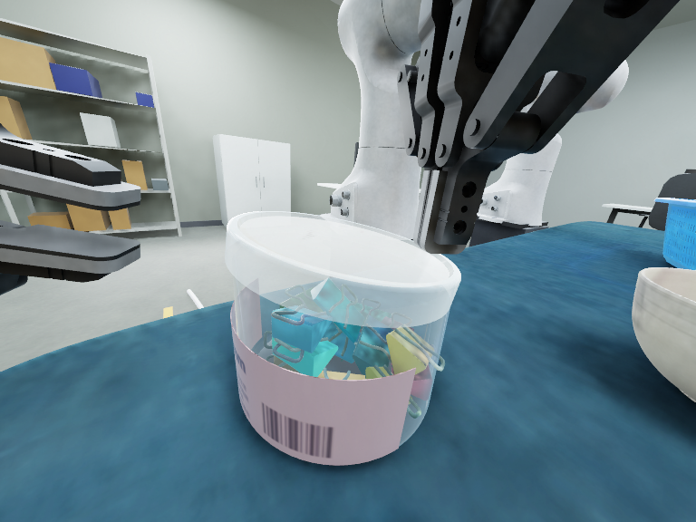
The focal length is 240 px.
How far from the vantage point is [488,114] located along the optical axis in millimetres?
73

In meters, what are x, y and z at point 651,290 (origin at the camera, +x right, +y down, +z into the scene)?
(0.167, 0.016, 0.132)

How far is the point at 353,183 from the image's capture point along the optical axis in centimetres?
40.1

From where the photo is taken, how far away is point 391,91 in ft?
1.11

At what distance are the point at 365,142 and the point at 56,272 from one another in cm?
37.5

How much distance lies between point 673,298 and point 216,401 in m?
0.23

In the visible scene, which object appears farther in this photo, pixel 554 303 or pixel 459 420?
pixel 554 303

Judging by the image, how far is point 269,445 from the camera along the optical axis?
3.76 inches

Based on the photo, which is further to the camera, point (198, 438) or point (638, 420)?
point (638, 420)

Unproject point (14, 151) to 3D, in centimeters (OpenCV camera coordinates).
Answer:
(-10.4, -3.4, 7.5)

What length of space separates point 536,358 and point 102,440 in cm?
22.7

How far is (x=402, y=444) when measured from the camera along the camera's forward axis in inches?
3.92

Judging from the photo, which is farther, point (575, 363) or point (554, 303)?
point (554, 303)

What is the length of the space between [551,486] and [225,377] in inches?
5.74

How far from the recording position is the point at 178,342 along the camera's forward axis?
0.15 meters

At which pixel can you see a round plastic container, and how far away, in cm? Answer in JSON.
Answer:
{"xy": [323, 382], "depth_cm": 7.4}

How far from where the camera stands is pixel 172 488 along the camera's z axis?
0.266 feet

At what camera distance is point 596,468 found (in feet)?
0.32
